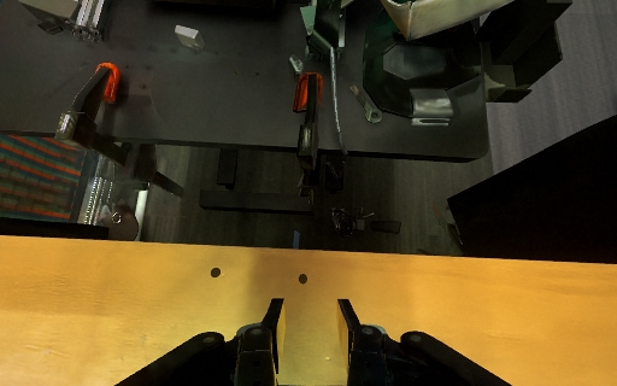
### State the lateral offset of pixel x=371, y=98 with respect to the gripper tips. Give it in centimeters.
right by 7.0 centimeters

### Up or down, and how much, to bring the fingers in line with the spanner at x=364, y=105 in the wrist camera picture, in centimeters?
up by 16.7 centimeters

### How far is the spanner at x=364, y=105 displaced sideways from the gripper fingers, in centimeters?
right by 6.2 centimeters

### Are the gripper fingertips closer than 7.6 centimeters to pixel x=153, y=245? Return a boolean.
false

